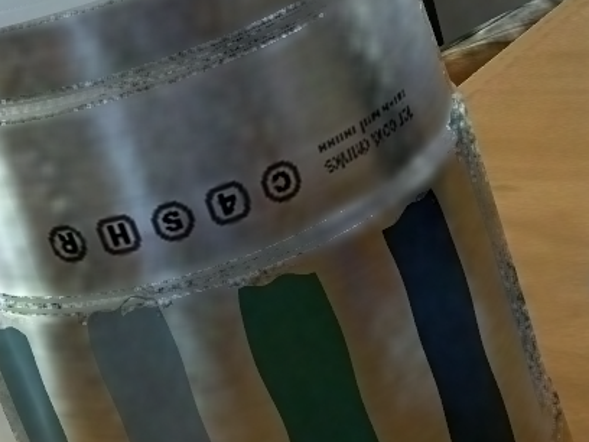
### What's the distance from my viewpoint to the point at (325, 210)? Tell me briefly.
Approximately 15.5 cm.

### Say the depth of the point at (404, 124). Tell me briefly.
About 16.2 cm from the camera.

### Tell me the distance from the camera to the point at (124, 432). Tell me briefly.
16.3 cm from the camera.

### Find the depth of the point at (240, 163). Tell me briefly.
The camera is 15.0 cm from the point at (240, 163).

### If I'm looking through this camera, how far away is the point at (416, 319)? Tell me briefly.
It's 16.3 cm away.

